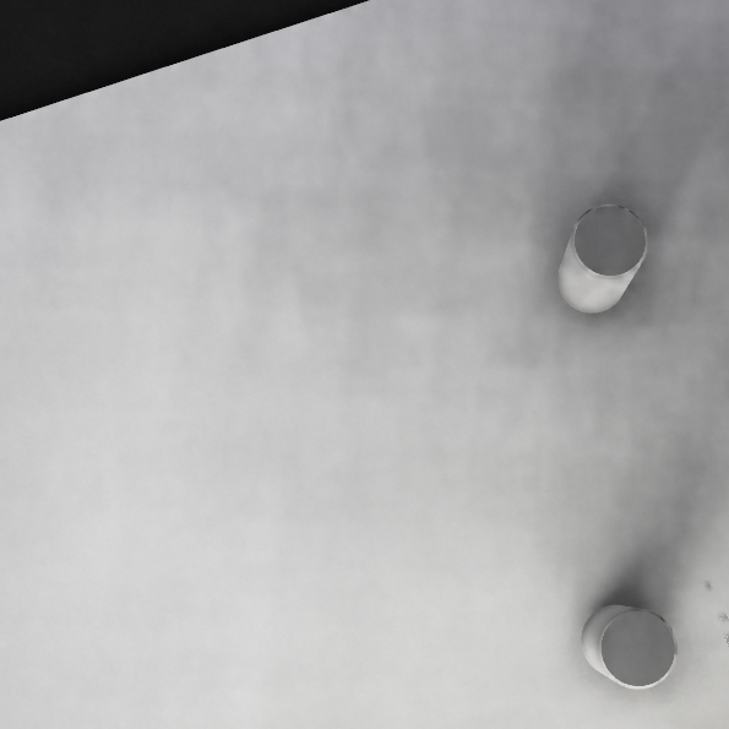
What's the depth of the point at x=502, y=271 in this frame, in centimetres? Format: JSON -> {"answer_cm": 16.0}
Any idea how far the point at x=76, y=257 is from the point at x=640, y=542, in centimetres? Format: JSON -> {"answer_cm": 7.0}
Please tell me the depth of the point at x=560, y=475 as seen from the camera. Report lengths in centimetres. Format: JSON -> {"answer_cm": 15.6}
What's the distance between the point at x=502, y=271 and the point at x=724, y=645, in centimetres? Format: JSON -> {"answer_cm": 4.7}
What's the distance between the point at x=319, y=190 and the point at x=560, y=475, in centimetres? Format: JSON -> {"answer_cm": 4.2}
